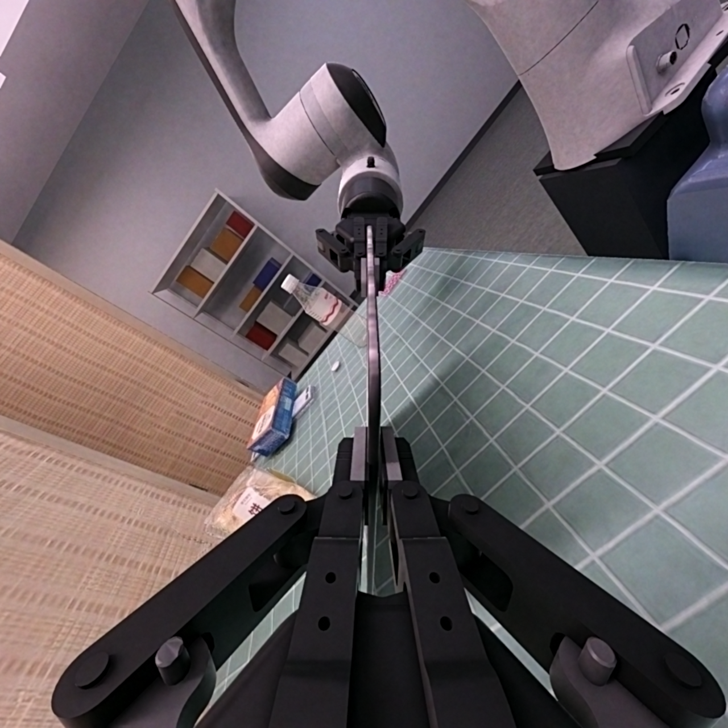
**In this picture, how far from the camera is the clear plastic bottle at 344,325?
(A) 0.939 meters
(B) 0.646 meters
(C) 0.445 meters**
B

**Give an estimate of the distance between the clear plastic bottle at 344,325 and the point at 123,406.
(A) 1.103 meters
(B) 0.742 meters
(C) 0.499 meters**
B

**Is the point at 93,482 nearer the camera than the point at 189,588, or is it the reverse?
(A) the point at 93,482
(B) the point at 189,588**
B

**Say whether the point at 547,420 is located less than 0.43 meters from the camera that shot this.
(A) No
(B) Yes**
B

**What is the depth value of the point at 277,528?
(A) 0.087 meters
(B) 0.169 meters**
A

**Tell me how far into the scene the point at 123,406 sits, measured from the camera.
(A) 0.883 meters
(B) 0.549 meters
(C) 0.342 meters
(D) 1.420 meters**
A

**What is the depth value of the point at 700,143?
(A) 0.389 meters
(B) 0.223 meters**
A

